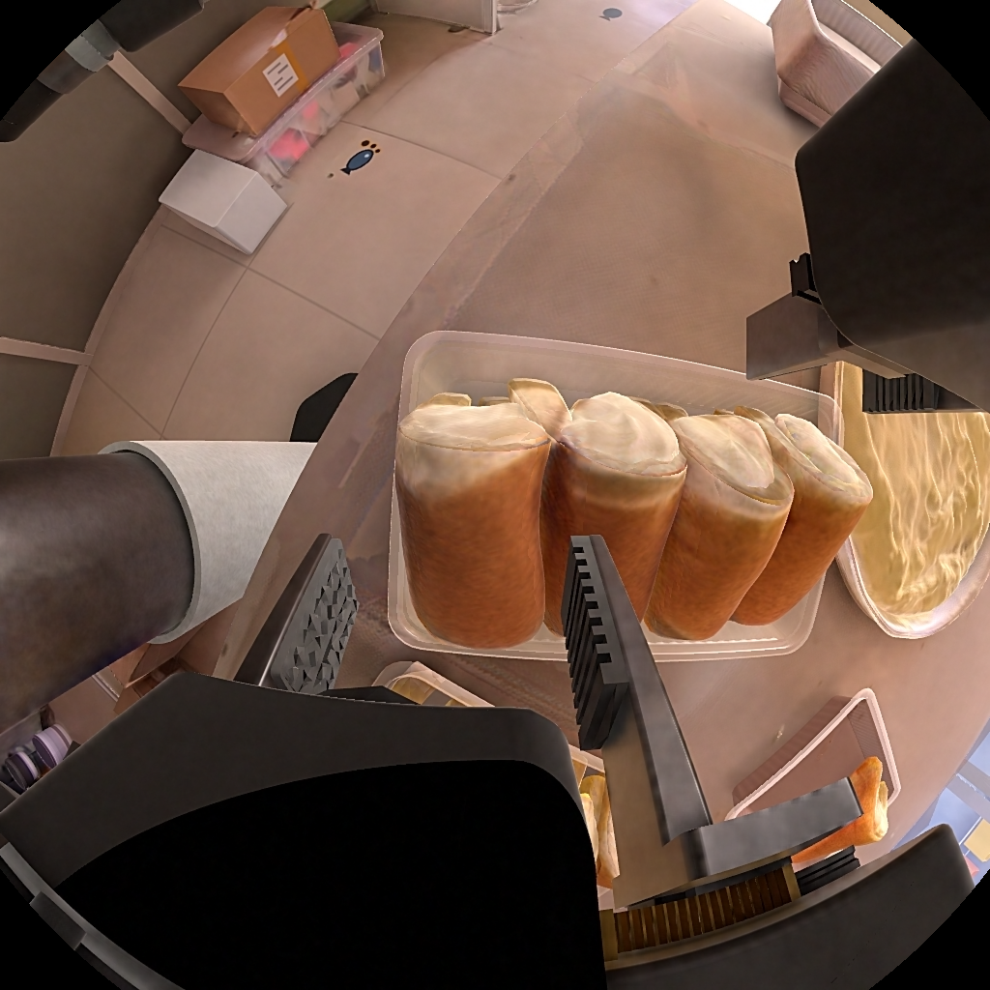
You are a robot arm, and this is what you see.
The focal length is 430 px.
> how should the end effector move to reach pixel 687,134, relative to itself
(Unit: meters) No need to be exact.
Approximately 0.12 m to the right, 0.16 m up and 0.19 m forward.
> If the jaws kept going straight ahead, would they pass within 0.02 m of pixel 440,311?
no
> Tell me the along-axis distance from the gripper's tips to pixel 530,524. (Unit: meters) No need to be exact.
0.04 m forward.
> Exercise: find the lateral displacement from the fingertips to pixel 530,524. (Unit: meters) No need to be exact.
Should be 0.02 m to the right.
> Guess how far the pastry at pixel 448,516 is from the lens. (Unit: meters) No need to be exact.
It's 0.13 m away.
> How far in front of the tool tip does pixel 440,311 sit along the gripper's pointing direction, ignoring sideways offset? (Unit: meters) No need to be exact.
0.13 m.
